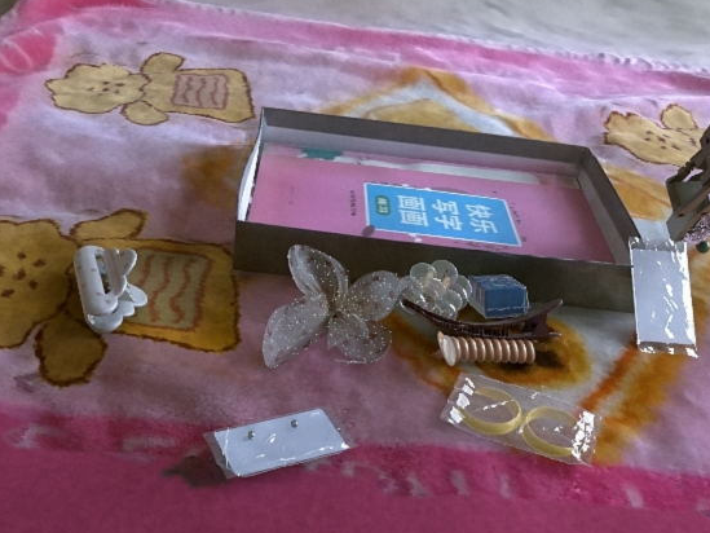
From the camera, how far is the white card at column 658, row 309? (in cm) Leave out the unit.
67.1
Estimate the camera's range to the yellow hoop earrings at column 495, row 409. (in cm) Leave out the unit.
56.7
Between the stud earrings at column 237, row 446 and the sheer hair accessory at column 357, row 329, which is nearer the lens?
stud earrings
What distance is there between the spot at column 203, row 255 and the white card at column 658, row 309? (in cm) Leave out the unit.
33.6
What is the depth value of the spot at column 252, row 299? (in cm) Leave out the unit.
65.3
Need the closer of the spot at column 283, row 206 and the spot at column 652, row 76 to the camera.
spot at column 283, row 206
